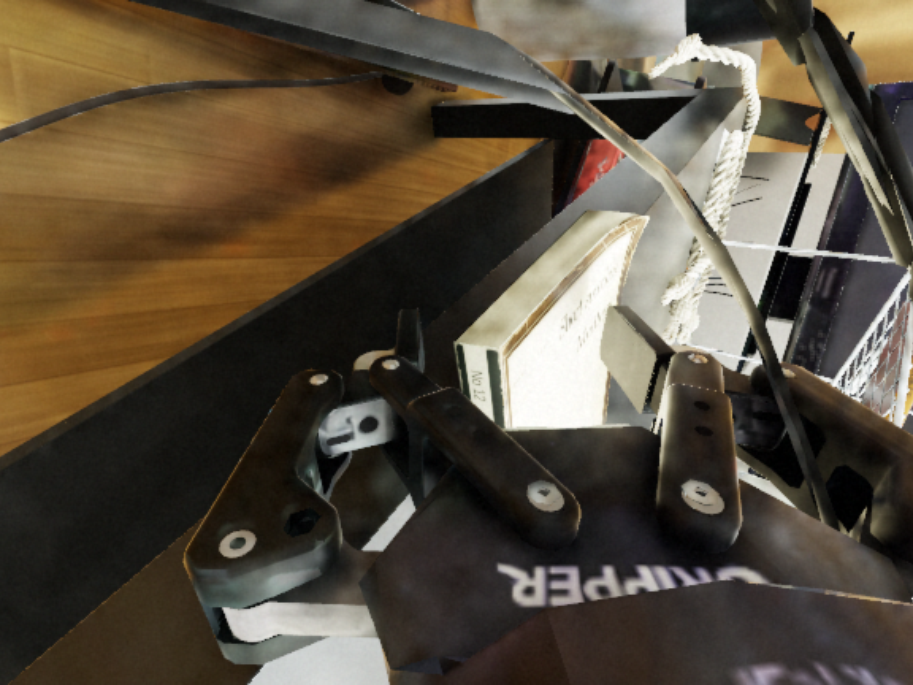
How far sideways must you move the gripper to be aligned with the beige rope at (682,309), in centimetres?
23.4 cm right

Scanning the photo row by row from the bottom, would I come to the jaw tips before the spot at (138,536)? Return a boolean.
false

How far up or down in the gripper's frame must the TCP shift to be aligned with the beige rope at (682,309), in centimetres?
11.0 cm down

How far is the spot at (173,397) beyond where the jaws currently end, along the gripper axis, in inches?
around 3.9 in

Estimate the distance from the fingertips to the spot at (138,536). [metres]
around 0.309 m

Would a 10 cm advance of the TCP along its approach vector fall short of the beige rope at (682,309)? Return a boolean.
true

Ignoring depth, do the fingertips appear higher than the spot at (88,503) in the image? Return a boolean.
true

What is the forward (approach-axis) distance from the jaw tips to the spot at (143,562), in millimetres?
around 56 mm

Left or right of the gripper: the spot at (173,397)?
left

